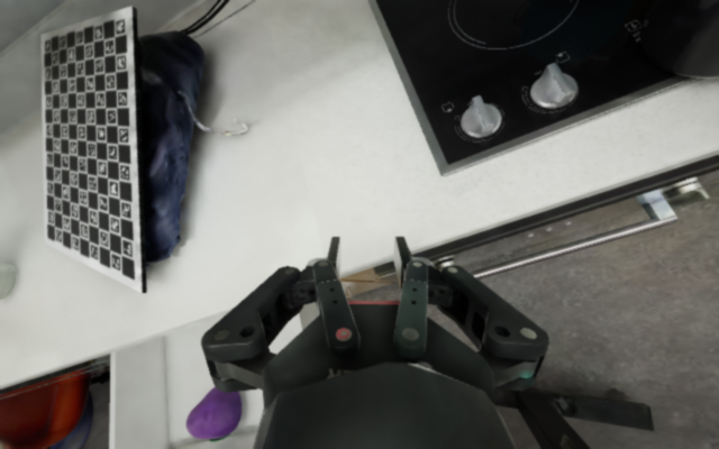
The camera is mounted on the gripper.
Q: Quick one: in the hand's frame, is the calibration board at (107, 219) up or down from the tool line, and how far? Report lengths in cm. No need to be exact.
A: Down by 5 centimeters
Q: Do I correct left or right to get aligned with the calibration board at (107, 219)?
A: Left
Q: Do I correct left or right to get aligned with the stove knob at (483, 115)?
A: Right
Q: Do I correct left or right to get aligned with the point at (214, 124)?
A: Left
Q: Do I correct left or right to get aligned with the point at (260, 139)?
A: Left
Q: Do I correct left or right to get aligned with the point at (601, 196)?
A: Right
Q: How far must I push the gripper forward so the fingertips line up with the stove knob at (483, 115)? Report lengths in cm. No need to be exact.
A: 12 centimeters
